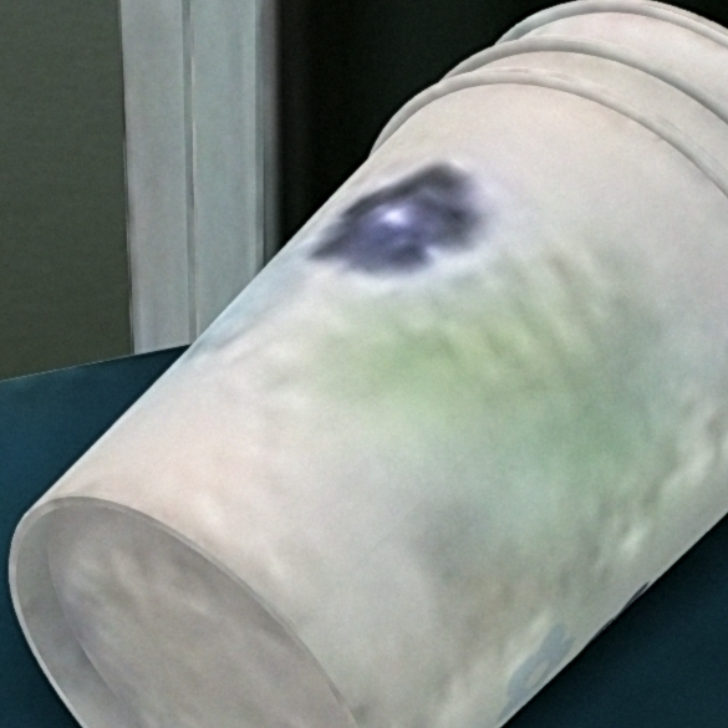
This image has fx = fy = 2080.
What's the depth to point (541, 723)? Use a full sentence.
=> Along the camera's viewing axis, point (541, 723) is 26 cm out.
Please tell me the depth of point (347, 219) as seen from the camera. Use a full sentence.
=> The distance between the lens and point (347, 219) is 25 cm.
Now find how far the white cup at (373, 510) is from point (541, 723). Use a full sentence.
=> The white cup at (373, 510) lies at a distance from point (541, 723) of about 6 cm.
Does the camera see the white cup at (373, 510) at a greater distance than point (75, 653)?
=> Nope.
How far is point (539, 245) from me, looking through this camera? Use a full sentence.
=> The distance between the lens and point (539, 245) is 24 cm.
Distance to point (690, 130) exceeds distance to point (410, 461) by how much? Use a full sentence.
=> The camera's distance to point (690, 130) is greater than its distance to point (410, 461) by 4 cm.
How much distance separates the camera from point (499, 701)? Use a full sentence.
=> In camera coordinates, point (499, 701) has a depth of 23 cm.
